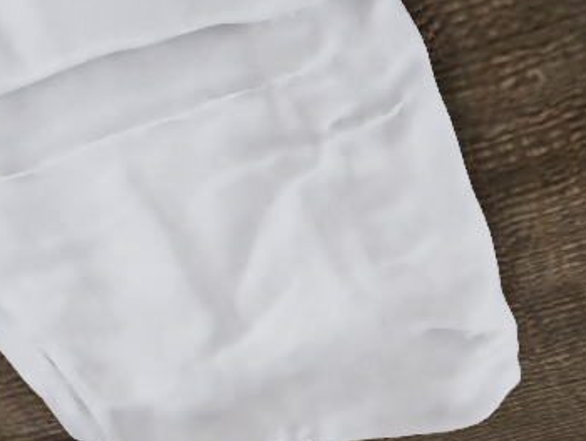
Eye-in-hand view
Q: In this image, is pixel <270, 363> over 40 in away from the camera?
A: No.
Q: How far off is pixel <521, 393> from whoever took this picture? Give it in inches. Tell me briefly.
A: The picture puts pixel <521, 393> at a depth of 17.5 in.
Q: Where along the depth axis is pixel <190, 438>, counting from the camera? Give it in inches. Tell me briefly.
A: The range from the camera to pixel <190, 438> is 17.7 in.
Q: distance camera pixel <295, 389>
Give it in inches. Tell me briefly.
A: The range from the camera to pixel <295, 389> is 17.1 in.
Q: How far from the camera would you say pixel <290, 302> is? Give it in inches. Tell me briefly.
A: The distance from the camera to pixel <290, 302> is 16.1 in.
